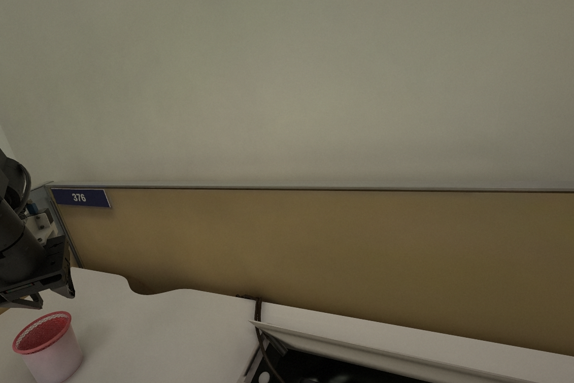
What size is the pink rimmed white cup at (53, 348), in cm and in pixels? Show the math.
Real span: about 12.6 cm
Endpoints: (33, 321), (72, 374)
Apparent span = sqrt((72 - 33)^2 + (374 - 321)^2) = 66 px
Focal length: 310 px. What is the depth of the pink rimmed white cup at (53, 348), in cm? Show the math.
Distance = focal length * real span / apparent span = 310 * 12.6 / 66 = 59.2 cm
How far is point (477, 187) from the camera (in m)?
0.436
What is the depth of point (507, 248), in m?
0.451
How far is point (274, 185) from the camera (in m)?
0.575
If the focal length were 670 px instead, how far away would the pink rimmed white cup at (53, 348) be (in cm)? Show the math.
Distance = focal length * real span / apparent span = 670 * 12.6 / 66 = 127.9 cm
